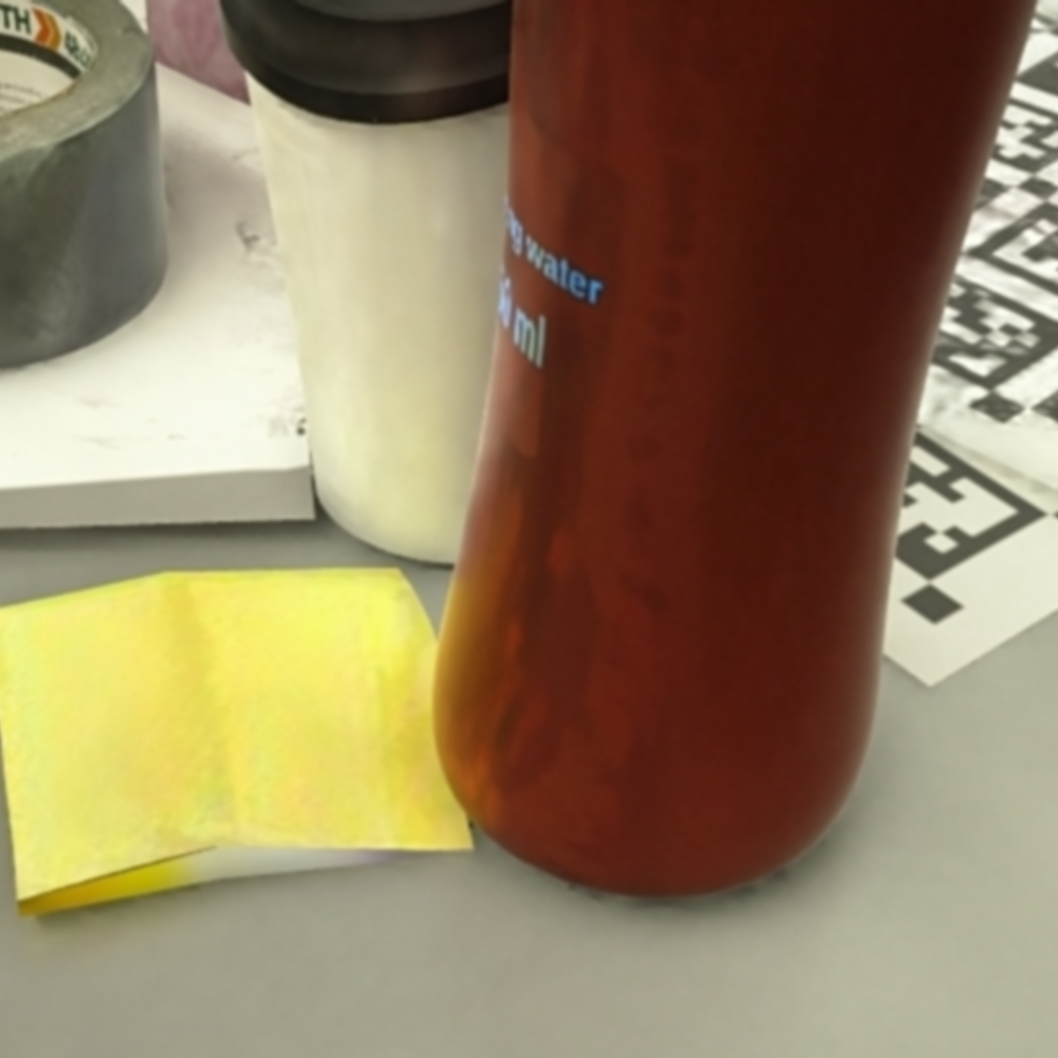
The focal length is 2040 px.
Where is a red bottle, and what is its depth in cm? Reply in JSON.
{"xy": [772, 232], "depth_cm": 25.0}
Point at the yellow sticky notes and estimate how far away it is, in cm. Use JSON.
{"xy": [183, 694], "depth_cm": 35.3}
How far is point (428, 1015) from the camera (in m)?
0.308
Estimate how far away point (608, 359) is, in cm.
26.9
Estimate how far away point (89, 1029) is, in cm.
30.2
